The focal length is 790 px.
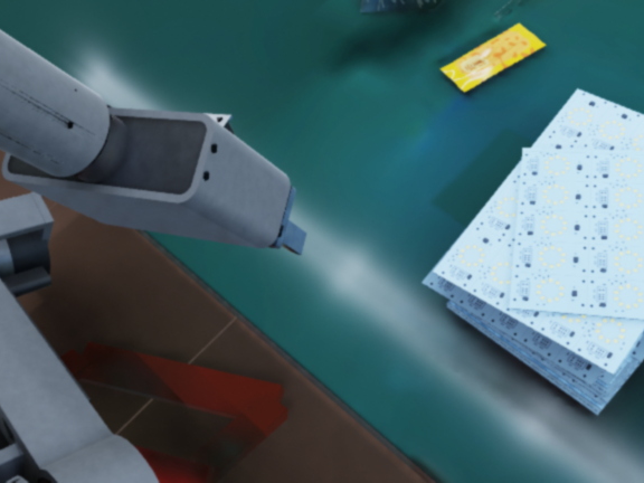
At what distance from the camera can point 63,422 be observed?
45.4 cm

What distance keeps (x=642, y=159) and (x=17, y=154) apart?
547 millimetres

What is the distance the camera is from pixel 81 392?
47.3 cm

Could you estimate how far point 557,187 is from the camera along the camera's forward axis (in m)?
0.71

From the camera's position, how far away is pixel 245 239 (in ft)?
1.42

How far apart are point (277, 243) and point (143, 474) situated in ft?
0.48

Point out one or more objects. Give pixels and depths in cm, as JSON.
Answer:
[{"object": "panel", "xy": [606, 223], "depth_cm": 68.2}, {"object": "yellow snack packet", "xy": [484, 68], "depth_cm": 92.2}]

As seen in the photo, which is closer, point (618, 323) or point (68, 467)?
point (68, 467)

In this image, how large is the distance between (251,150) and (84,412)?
186 millimetres

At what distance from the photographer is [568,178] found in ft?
2.34

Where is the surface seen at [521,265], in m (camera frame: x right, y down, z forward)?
(0.168, 0.020, 0.676)

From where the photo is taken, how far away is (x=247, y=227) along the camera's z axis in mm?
422

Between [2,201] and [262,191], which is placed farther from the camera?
[2,201]

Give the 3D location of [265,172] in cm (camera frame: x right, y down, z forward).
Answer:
(-3.0, -3.7, 42.7)

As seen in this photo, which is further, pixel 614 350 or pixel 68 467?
pixel 614 350

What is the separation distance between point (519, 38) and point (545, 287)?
0.39m

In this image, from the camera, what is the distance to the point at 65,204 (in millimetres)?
466

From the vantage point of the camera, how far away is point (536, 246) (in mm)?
683
